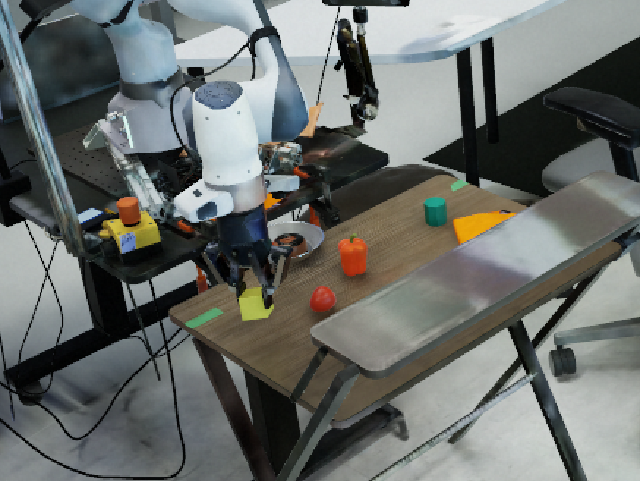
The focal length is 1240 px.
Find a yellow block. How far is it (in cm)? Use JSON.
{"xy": [251, 308], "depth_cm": 190.1}
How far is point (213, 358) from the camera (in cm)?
200.2
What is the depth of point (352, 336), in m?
1.69
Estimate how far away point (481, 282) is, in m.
1.79
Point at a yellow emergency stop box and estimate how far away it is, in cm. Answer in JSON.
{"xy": [144, 242], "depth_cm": 216.9}
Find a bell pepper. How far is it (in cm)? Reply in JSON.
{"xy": [353, 255], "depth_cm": 205.5}
